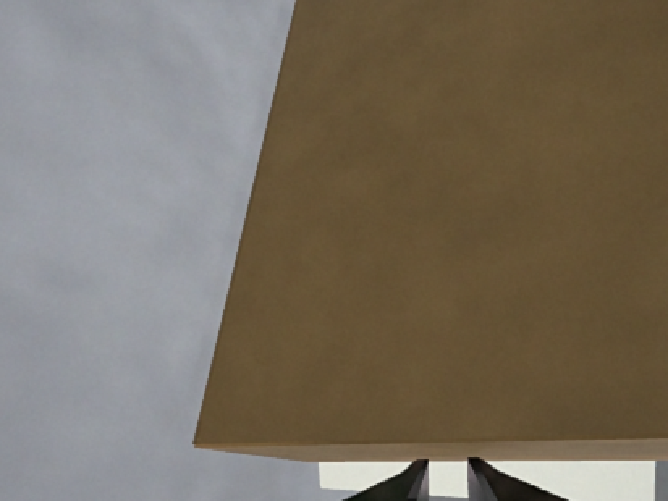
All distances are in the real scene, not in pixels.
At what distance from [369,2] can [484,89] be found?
13.3 centimetres

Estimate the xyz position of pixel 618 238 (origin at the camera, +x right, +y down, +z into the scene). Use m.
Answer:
(0.100, -0.005, 0.146)

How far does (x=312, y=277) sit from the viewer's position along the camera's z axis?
0.23m

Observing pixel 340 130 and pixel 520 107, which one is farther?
pixel 340 130

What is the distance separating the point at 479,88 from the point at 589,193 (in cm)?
8.6

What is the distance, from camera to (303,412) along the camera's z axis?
195mm

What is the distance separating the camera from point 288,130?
0.983 feet

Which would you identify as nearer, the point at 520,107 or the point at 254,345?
the point at 520,107

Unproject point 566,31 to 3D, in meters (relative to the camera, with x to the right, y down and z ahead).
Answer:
(0.107, -0.102, 0.205)

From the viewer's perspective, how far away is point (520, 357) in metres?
0.15

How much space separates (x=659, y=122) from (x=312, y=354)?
0.17 metres

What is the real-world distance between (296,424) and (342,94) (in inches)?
7.43

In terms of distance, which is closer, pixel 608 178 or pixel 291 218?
pixel 608 178

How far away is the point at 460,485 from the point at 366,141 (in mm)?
189

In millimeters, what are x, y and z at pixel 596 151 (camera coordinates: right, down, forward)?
(102, -40, 168)

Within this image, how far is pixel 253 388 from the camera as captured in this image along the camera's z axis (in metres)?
0.22

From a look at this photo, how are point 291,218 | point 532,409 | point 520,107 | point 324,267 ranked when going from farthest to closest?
point 291,218
point 324,267
point 520,107
point 532,409

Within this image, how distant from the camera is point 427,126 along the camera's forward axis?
0.23 m

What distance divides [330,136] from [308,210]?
1.91 inches

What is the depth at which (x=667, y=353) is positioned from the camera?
12.0 centimetres

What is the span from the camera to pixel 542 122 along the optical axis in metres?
0.19

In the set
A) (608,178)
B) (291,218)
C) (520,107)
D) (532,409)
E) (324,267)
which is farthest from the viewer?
(291,218)

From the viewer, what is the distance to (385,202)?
0.22m
